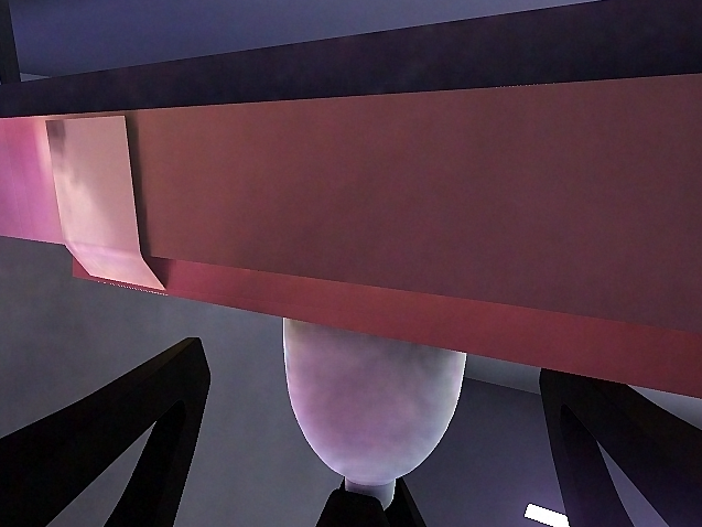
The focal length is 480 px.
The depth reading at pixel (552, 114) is 51 millimeters.
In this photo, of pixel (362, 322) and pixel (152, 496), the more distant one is pixel (152, 496).
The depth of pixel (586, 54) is 301 millimeters.
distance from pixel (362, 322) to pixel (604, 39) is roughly 310 millimeters
